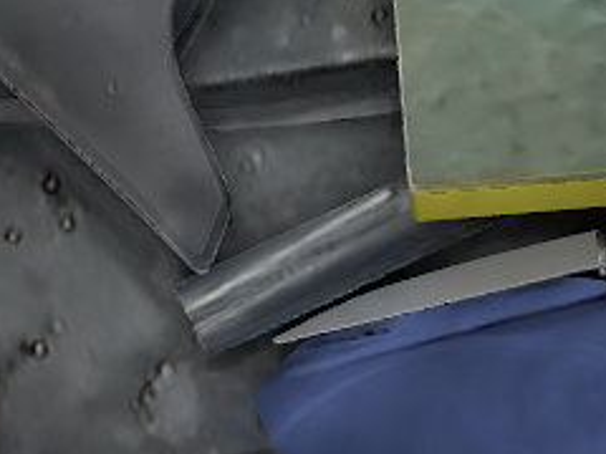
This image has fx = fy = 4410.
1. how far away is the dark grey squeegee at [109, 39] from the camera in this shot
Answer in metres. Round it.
1.4
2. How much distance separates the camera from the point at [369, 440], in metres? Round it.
1.3
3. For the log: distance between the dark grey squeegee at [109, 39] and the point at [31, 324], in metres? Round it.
0.1
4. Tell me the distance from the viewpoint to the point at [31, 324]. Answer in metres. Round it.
1.4
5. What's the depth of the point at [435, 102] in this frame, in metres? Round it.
1.3
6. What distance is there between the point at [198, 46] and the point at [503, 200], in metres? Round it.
0.1
